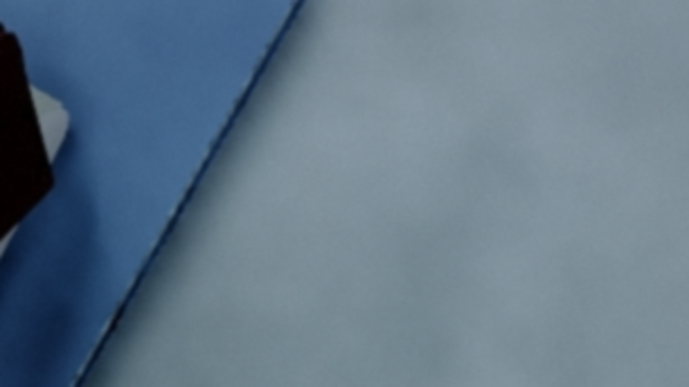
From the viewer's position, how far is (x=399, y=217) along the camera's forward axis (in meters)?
0.134

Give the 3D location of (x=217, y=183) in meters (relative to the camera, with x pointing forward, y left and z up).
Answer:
(0.136, 0.026, 0.002)

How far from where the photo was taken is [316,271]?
13.6 cm

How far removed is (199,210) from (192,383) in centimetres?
3.7

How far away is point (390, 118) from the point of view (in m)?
0.133

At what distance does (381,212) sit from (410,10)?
0.042 metres

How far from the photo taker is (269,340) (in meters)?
0.138

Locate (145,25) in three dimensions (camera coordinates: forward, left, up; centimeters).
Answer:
(12.3, 3.7, 3.1)

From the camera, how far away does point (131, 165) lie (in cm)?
12.5

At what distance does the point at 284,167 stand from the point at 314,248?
1.8 centimetres

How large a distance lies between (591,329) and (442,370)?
0.105ft

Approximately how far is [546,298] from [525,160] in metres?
0.029

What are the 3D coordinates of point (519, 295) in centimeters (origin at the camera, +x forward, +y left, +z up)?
(13.4, -3.7, -2.1)

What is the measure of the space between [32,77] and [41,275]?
3.8 cm

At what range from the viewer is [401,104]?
132 millimetres

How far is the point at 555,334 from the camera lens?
0.441 ft

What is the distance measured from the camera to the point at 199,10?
0.122 meters

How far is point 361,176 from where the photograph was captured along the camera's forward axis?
0.440 ft
